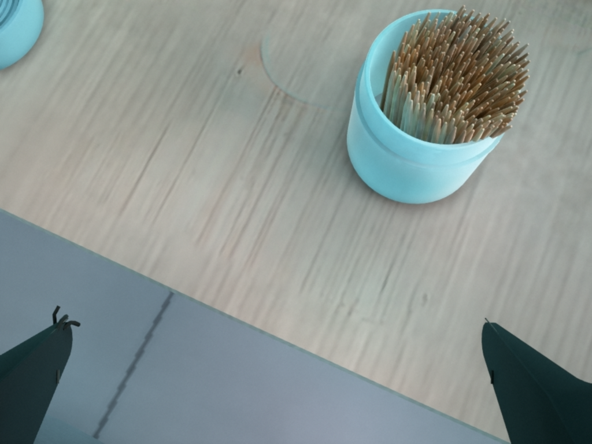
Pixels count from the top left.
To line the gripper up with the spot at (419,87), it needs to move 41 mm right.
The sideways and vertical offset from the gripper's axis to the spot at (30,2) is 100 mm left and 60 mm up.
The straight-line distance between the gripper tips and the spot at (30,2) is 184 mm.
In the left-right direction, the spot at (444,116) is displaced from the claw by 49 mm right.
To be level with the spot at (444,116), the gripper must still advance 64 mm.
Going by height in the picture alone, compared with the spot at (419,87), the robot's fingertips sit lower.
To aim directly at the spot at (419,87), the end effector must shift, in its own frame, up.
